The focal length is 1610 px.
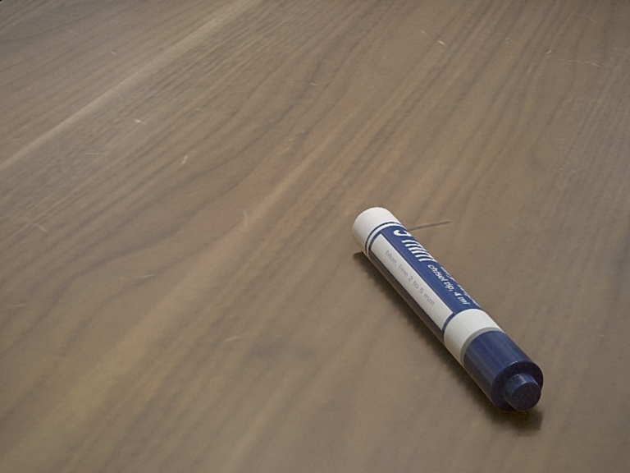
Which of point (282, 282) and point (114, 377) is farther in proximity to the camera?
point (282, 282)

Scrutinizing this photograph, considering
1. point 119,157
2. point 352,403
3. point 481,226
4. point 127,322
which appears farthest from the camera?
point 119,157

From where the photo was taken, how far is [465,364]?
0.495m

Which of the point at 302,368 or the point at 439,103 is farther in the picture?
the point at 439,103

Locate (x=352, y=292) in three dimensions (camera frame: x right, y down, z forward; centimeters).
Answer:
(1.3, 1.9, 55.1)

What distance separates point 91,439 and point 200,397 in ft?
0.129

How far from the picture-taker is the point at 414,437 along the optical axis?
47.0cm

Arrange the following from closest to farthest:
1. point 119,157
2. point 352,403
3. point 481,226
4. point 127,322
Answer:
point 352,403 < point 127,322 < point 481,226 < point 119,157

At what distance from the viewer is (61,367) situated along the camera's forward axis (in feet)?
1.627

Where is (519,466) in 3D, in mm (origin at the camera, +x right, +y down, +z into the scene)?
(58, 65, 459)

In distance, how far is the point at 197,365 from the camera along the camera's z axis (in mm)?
501

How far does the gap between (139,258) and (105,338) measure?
0.194ft

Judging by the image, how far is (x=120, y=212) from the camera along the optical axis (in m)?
0.601

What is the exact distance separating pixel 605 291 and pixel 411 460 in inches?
5.27

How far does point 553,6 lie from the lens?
866mm

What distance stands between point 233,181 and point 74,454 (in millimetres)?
201

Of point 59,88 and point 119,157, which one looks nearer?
point 119,157

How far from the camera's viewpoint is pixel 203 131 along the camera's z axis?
0.678 m

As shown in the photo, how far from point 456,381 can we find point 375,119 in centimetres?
22.4

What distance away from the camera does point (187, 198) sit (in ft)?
2.020

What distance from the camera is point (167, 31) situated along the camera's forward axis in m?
0.797

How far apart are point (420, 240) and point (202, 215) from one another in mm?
82

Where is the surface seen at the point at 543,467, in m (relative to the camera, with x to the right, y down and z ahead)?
(0.065, 0.066, 0.458)
